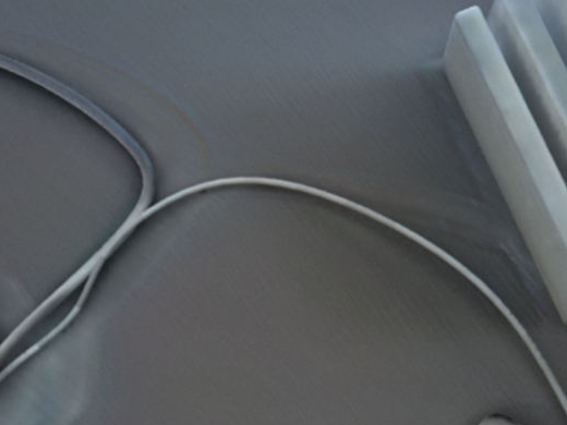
Estimate the distance that separates pixel <122, 36> and pixel <237, 157>. Use inches.

4.6 inches

what is distance of pixel <214, 295> to the camera
Use inches.

29.2 inches

how far is pixel <470, 147> from pixel <214, 295> in real life
Use inches.

7.6 inches

Give an estimate of the distance between pixel <329, 396> and pixel <566, 326>. Use inches.

6.1 inches

In this photo, does pixel <566, 326> lie less than 60 inches from the point the shot was taken from? True or false?

True

the camera and pixel <203, 193> more than 20 inches apart? True or false?

True

What's the distance from my viewpoint to pixel <237, 157> (inches)?

30.1 inches

